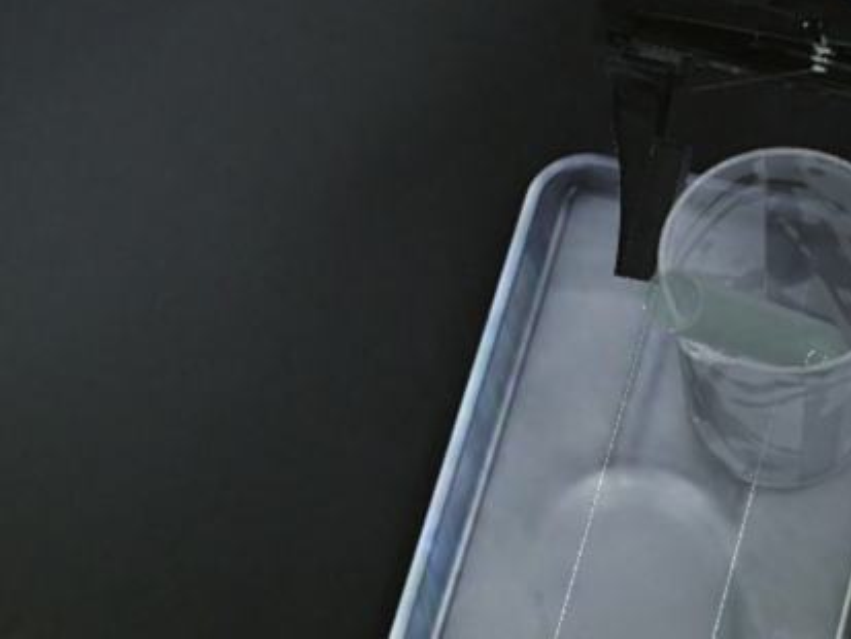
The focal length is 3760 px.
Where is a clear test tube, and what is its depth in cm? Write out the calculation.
Position in the image: (662, 301)
Edge pixels: (733, 352), (754, 295)
Span in pixels = √((754 − 733)² + (352 − 295)²) = 61 px
Actual span ≈ 1.8 cm
Depth = focal length × actual span / span in pixels = 3760 × 1.8 / 61 = 111.0 cm
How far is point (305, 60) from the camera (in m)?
1.313
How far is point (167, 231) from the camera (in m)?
1.282
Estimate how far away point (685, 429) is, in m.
1.236
